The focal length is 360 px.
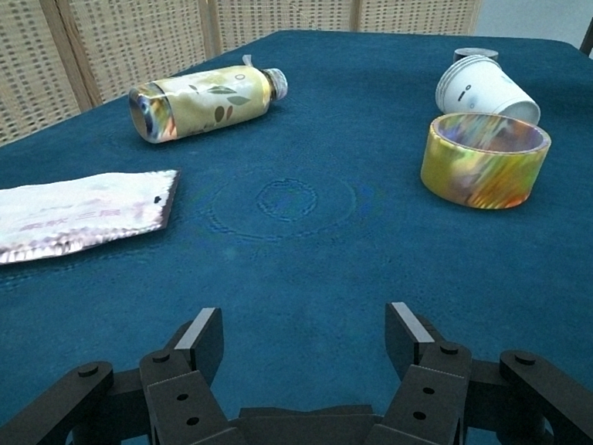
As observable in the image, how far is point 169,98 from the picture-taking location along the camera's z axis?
1.239 ft

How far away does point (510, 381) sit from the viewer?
94mm

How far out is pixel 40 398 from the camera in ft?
0.289

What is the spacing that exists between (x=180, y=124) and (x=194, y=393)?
36.0 cm

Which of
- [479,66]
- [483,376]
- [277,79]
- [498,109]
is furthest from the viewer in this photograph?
[277,79]

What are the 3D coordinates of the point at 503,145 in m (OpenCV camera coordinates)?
(0.190, -0.071, 0.328)

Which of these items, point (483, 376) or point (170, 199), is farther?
point (170, 199)

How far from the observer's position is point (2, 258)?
23.9 cm

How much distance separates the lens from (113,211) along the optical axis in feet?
0.891

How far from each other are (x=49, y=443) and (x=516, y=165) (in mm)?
299

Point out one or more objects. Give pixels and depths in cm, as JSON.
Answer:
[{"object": "yellow tape roll", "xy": [482, 178], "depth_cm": 27.3}, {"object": "yellow drink bottle", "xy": [197, 111], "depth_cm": 39.6}]

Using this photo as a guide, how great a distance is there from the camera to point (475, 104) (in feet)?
1.203

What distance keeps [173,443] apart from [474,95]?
15.98 inches

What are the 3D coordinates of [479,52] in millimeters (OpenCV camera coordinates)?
(297, -275, 578)

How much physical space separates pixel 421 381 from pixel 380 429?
2.2 cm

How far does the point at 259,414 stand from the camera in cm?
8.2

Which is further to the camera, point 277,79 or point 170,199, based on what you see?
point 277,79

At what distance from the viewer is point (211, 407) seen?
0.075 meters
